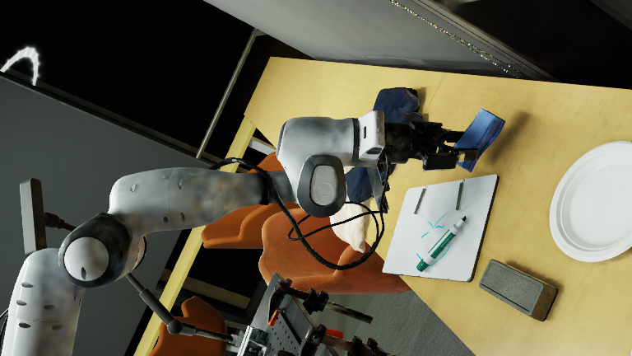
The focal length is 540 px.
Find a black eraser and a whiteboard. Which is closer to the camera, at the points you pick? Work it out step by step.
Black eraser: at (520, 289), depth ≈ 77.5 cm
Whiteboard: at (410, 231), depth ≈ 114.8 cm
Depths: 77.5 < 114.8
Closer: black eraser
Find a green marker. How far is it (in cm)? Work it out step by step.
Location: (435, 250)
Edges: (425, 262), (465, 217)
Size in the image = √((465 − 425)² + (262 − 217)²) = 60 px
Real size ≈ 11.8 cm
Distance from the camera = focal length × real size ÷ size in the image = 540 × 11.8 ÷ 60 = 106.2 cm
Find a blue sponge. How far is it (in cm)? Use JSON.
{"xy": [472, 136], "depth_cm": 97.6}
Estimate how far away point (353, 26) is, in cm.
160.4
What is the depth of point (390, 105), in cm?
139.0
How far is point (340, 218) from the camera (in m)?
1.471
